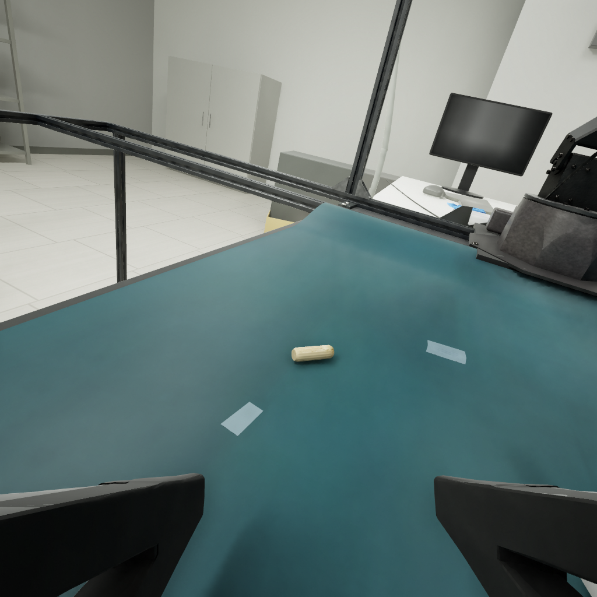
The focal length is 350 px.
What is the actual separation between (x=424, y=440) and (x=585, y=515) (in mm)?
119

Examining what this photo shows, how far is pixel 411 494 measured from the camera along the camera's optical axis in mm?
136

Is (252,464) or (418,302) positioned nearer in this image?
(252,464)

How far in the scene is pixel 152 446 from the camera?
13.1cm

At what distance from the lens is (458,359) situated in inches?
9.28

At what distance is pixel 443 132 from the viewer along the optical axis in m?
1.58

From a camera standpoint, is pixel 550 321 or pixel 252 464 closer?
pixel 252 464

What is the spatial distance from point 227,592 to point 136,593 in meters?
0.04

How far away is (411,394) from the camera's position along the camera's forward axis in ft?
0.63

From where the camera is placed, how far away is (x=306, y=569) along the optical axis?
0.346 feet

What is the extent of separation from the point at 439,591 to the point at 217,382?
0.376ft

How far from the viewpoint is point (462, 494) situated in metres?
0.08

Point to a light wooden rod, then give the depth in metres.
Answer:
(312, 354), 0.195 metres

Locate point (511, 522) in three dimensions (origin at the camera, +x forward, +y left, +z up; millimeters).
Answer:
(67, -41, -43)

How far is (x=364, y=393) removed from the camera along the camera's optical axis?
0.604 ft

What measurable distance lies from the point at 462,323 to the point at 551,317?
130 millimetres

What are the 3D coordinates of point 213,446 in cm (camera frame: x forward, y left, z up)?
(13.6, 3.4, -5.9)

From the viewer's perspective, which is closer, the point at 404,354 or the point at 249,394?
the point at 249,394
